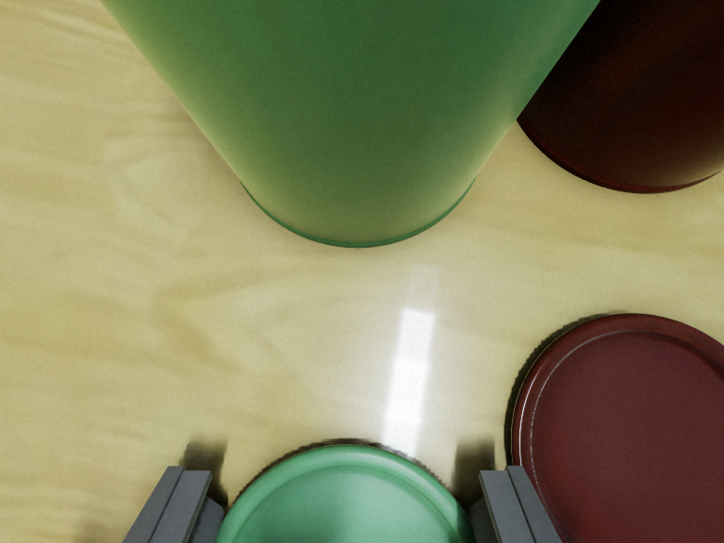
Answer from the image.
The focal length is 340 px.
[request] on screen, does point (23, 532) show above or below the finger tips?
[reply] Below
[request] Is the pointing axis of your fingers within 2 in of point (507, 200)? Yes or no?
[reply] No
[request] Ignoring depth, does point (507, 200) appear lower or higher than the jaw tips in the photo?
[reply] Higher
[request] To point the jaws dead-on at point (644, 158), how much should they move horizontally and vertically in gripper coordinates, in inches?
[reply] Right 3.8 in; up 3.4 in
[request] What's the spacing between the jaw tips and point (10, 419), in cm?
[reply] Approx. 11.4 cm
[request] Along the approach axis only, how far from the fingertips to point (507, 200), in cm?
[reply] Approx. 5.6 cm
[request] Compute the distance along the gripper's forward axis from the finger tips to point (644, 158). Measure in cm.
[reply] Approx. 4.4 cm
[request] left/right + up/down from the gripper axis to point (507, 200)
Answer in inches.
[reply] Right 2.4 in; up 2.7 in
